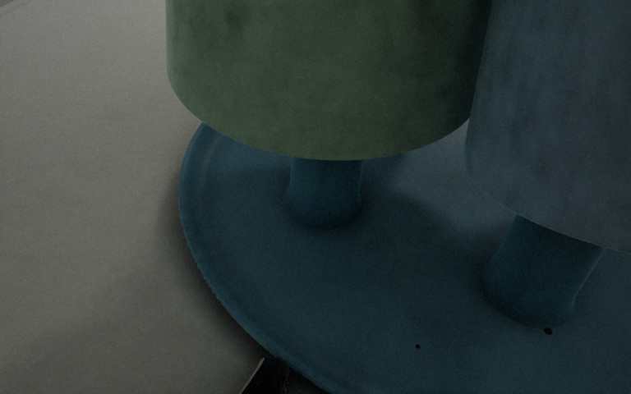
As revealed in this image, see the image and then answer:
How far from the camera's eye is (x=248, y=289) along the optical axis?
13.3cm

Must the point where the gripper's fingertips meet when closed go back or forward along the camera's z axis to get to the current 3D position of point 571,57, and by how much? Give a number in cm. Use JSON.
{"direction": "back", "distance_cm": 4.4}

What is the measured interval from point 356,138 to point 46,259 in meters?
0.101

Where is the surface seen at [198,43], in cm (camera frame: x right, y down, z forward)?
(-2.3, -3.0, 9.5)

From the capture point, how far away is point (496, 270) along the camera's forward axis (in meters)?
0.134

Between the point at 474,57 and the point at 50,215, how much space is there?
5.20 inches

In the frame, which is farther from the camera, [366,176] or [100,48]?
[100,48]

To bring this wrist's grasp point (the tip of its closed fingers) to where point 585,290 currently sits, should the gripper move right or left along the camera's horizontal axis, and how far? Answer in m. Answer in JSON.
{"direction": "right", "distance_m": 0.033}

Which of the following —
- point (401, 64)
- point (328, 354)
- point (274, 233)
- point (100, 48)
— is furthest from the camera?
point (100, 48)

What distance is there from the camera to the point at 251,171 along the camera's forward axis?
0.171m

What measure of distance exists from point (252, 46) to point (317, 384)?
0.237 ft

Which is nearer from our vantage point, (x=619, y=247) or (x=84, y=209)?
(x=619, y=247)

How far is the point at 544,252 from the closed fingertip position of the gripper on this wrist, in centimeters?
3.6

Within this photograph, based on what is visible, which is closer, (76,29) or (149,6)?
(76,29)

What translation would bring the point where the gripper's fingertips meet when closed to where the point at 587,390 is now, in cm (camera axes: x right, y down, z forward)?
(2.1, -0.1, 0.5)

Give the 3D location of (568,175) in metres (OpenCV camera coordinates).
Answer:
(0.037, -0.003, 0.072)

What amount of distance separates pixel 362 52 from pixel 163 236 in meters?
0.093

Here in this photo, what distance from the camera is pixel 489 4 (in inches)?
3.75

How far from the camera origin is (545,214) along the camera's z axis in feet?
0.251

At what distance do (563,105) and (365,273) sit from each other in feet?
0.264

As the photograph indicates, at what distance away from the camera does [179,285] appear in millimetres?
138

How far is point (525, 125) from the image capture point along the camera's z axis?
0.254ft

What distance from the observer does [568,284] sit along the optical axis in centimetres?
12.1

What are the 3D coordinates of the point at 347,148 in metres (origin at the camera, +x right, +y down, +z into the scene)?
(0.006, -0.010, 0.098)

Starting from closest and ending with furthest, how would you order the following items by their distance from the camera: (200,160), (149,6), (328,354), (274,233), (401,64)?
(401,64) < (328,354) < (274,233) < (200,160) < (149,6)

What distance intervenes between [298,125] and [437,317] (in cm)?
6.8

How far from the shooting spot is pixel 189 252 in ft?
0.481
